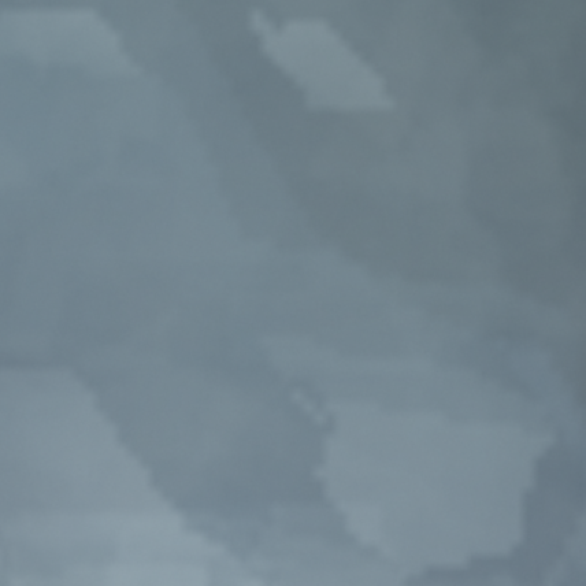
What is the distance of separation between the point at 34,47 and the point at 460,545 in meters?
0.04

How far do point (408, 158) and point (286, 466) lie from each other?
2.1 cm

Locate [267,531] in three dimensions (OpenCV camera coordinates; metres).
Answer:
(-0.002, 0.015, 0.066)

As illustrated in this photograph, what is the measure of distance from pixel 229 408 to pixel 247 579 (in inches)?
0.42

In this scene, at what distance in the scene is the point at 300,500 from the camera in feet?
0.22

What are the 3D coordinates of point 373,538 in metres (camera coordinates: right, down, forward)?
(0.005, 0.015, 0.066)

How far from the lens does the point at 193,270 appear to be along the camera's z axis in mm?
66

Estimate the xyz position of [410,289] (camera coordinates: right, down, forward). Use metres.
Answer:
(0.007, 0.000, 0.067)

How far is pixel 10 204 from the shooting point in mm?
66

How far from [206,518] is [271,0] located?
0.03 meters

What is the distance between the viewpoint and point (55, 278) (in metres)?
0.07

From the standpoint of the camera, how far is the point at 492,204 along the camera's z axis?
6.7 cm

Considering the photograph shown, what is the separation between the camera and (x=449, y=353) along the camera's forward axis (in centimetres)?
6.7

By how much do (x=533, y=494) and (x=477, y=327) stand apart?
11 mm

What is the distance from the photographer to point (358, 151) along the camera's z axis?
0.07 m

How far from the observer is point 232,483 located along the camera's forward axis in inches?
2.61

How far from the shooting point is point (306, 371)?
0.07 metres
